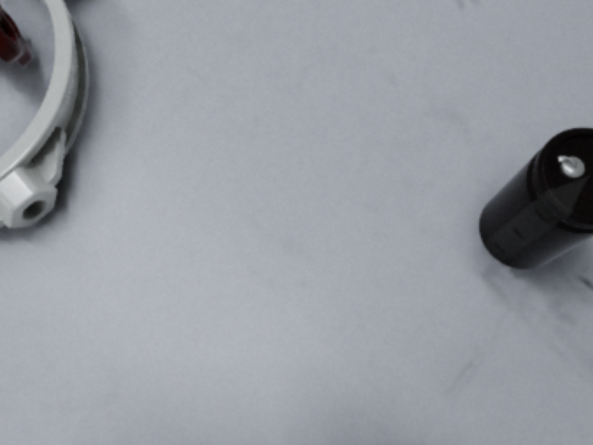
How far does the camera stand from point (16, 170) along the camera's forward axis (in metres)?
0.186

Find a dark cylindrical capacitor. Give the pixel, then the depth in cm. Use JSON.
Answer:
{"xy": [531, 210], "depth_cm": 16.7}

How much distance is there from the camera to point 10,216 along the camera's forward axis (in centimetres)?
18.5

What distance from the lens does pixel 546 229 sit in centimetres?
16.8

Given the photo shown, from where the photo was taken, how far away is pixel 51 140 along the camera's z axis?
0.197 m

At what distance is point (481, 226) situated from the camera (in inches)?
7.96
